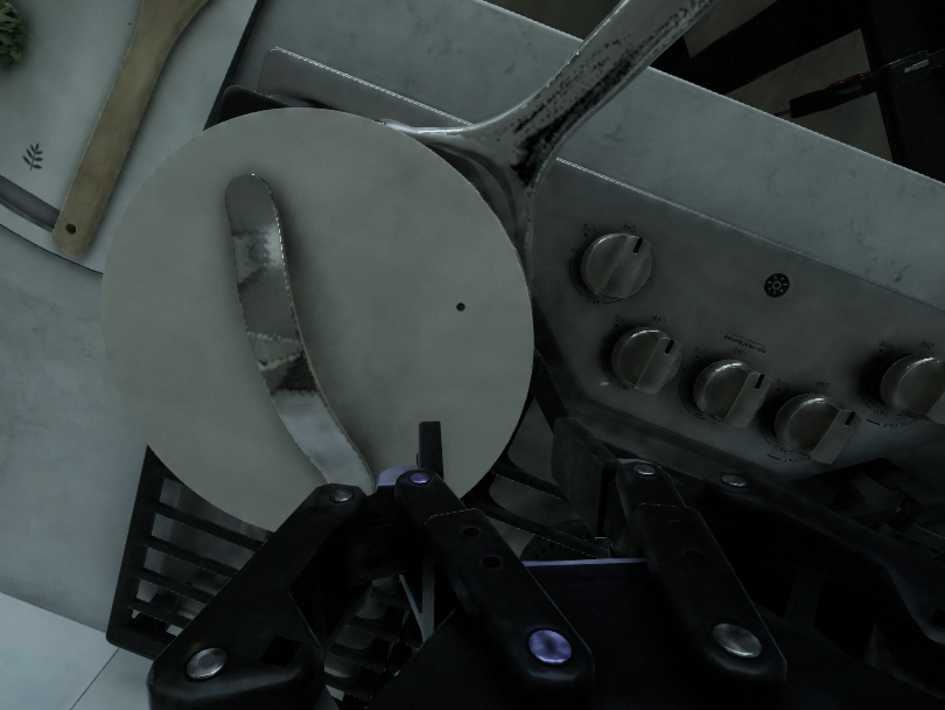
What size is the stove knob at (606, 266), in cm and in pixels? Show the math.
True size ≈ 4.3 cm
Edges: (581, 266), (650, 266)
Size in pixels = 650 − 581 = 69 px
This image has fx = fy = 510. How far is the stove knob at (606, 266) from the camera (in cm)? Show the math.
Depth = focal length × true size ÷ size in pixels = 510 × 4.3 ÷ 69 = 31.8 cm
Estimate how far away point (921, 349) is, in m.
0.349
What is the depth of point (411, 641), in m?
0.424
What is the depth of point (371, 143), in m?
0.203
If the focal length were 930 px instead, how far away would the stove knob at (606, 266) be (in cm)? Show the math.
Depth = focal length × true size ÷ size in pixels = 930 × 4.3 ÷ 69 = 58.0 cm
